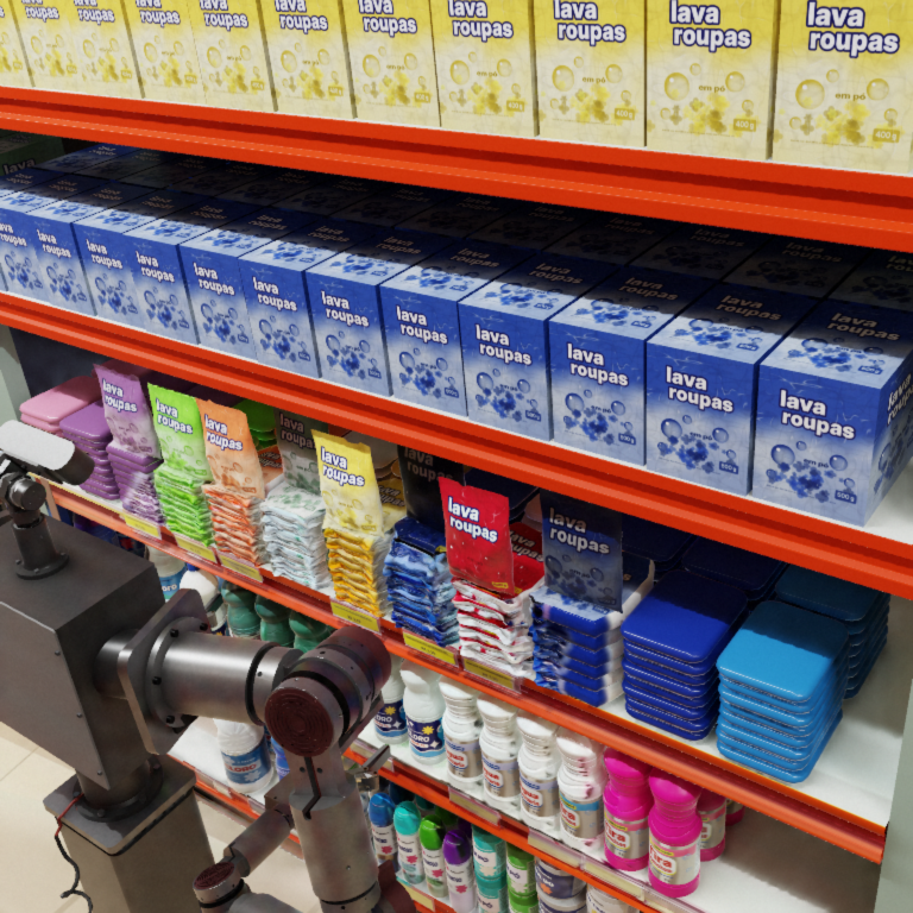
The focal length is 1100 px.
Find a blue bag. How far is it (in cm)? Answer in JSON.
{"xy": [575, 668], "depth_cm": 157.5}
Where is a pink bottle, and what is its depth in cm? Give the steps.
Position in the image: (666, 874)
Edge pixels: (649, 832), (701, 832)
Apparent size = 701 − 649 = 52 px
True size ≈ 7.7 cm
Depth = focal length × true size / apparent size = 1100 × 7.7 / 52 = 162.9 cm
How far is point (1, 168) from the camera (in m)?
2.316
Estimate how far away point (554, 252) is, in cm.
152.4
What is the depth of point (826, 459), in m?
1.186
